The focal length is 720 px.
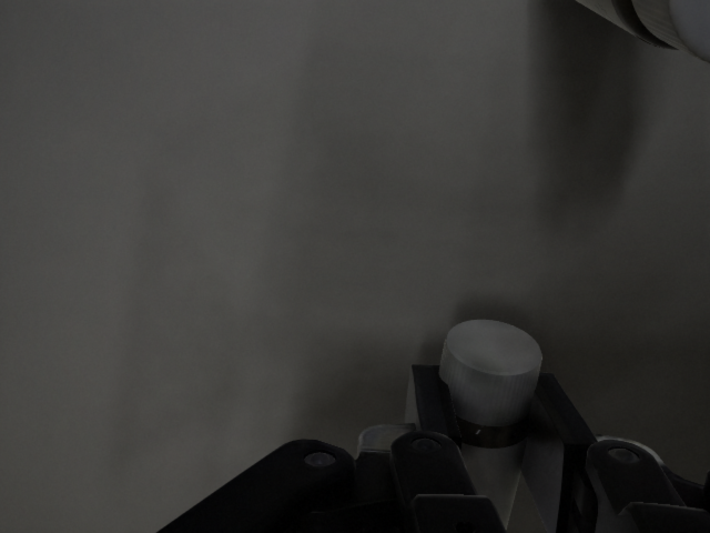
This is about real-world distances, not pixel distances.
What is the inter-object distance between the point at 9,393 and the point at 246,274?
82mm

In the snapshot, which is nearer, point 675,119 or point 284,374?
point 675,119

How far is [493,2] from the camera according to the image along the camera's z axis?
0.517ft

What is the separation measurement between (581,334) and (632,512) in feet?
0.33

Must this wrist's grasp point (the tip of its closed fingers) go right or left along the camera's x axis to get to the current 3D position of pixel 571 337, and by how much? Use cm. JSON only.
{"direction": "right", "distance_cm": 3.1}

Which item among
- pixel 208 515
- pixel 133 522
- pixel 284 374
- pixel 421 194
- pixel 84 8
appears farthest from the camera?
pixel 133 522

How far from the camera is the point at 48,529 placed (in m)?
0.24

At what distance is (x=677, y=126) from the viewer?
0.17 metres

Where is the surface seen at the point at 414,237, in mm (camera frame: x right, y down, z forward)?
(15, -7, 185)

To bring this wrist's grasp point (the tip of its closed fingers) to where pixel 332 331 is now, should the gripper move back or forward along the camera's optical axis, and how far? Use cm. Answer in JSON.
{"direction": "forward", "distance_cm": 2.8}

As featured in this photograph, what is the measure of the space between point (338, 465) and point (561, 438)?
0.04 meters

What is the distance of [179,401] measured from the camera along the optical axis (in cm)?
21.1

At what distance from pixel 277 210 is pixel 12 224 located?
0.223 ft

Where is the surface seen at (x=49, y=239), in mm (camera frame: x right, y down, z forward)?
(-78, -7, 186)

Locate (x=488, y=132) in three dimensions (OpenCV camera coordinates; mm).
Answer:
(32, -32, 171)

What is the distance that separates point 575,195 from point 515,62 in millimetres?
37

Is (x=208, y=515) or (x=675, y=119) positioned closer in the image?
(x=208, y=515)

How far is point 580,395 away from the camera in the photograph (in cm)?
20.8

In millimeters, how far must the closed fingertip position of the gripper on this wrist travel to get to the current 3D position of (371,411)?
48

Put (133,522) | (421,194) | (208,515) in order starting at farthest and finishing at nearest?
1. (133,522)
2. (421,194)
3. (208,515)

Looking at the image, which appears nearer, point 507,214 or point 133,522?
point 507,214

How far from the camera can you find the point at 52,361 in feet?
0.67

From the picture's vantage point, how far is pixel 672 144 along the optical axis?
172 mm

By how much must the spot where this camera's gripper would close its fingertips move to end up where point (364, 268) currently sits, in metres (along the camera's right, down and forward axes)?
(-0.026, -0.033, 0.018)

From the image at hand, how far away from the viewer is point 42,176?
178mm

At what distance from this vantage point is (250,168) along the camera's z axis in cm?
17.6

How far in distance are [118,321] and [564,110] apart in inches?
5.03
